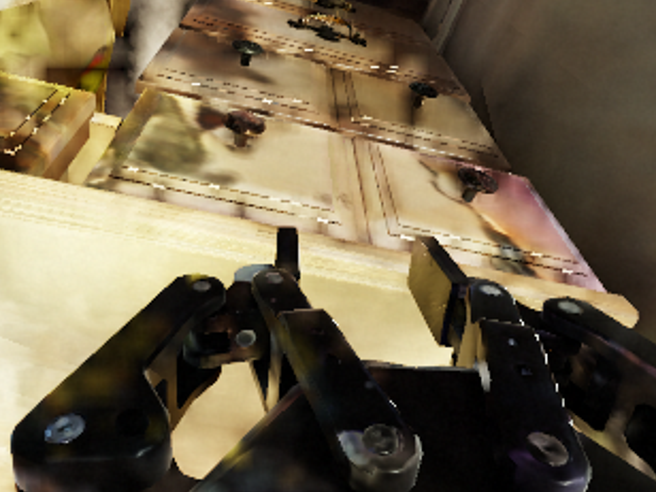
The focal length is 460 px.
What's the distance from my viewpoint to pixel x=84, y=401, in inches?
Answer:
approx. 3.0 in
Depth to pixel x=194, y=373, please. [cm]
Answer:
approx. 11.8 cm
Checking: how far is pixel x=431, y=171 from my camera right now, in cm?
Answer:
approx. 38.4 cm
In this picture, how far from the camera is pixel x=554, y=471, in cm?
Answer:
approx. 7.3 cm
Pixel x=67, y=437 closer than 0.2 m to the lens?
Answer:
yep
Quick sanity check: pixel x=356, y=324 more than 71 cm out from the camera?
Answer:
nope
